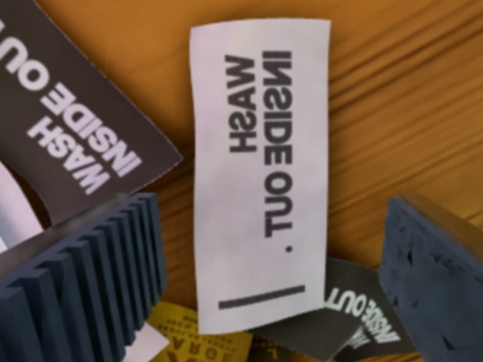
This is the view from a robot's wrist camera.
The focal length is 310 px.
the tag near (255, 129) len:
3 in.
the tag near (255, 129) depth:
3 in.
